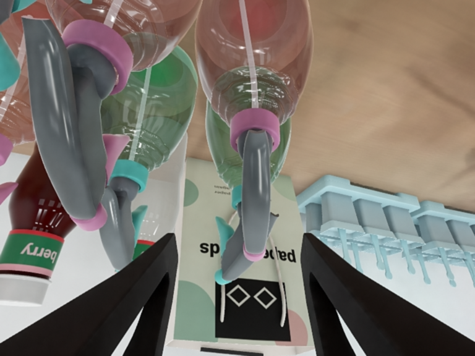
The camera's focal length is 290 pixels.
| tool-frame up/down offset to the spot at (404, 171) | down 13 cm |
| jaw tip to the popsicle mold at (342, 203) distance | 38 cm |
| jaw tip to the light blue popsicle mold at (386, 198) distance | 44 cm |
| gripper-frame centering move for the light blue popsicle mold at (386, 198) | right 25 cm; down 19 cm |
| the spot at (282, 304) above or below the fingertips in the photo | below |
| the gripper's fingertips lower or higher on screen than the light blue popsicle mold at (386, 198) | lower |
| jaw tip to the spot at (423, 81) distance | 29 cm |
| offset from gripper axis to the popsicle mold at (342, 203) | right 16 cm; down 18 cm |
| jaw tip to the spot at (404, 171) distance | 42 cm |
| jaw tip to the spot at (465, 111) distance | 36 cm |
